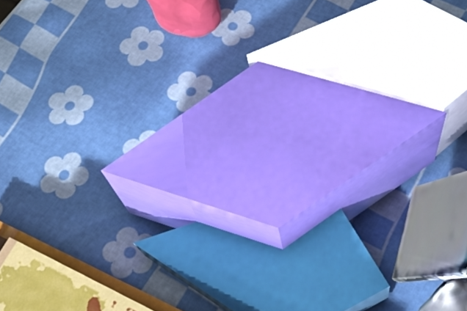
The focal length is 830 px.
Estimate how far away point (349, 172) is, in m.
0.445
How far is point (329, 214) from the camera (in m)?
0.470
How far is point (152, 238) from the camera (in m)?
0.472
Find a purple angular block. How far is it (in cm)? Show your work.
Pixel: (252, 150)
Edges: (230, 80), (326, 218)
Span in the image = sqrt((326 - 230)^2 + (218 - 80)^2) = 168 px
True span: about 9.5 cm
Depth = focal length * true span / span in the image = 830 * 9.5 / 168 = 46.9 cm
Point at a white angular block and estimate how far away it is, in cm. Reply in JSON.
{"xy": [360, 44], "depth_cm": 47.9}
